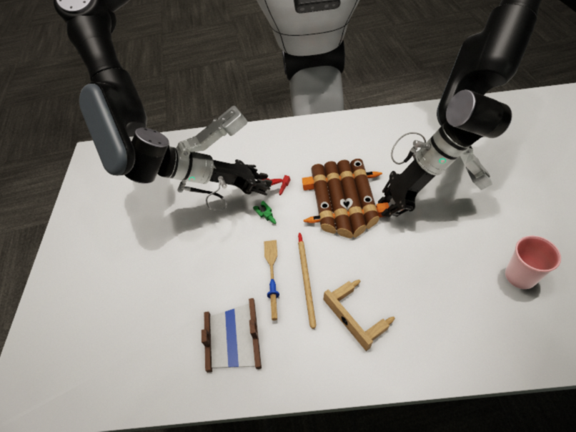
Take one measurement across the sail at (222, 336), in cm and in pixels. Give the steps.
Real size ≈ 9.6 cm
Opposite edges: (201, 339), (257, 333)
Size in the image = √((257 − 201)² + (339 − 333)²) = 56 px
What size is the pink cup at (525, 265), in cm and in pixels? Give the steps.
Real size ≈ 9.9 cm
Opposite edges: (509, 282), (550, 241)
Size in the image = √((550 − 509)² + (282 − 241)²) = 58 px
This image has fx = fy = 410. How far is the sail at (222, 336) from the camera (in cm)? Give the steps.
Distance = focal length × real size ÷ size in the image = 410 × 9.6 ÷ 56 = 70.3 cm
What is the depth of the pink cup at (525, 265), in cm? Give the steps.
Distance = focal length × real size ÷ size in the image = 410 × 9.9 ÷ 58 = 70.0 cm
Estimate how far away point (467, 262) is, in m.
0.769
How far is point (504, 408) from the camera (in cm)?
127.4
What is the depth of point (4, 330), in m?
1.594
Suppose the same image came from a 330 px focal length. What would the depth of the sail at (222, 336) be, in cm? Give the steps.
Distance = focal length × real size ÷ size in the image = 330 × 9.6 ÷ 56 = 56.6 cm
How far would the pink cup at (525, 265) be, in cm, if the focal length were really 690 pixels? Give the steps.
Distance = focal length × real size ÷ size in the image = 690 × 9.9 ÷ 58 = 117.8 cm
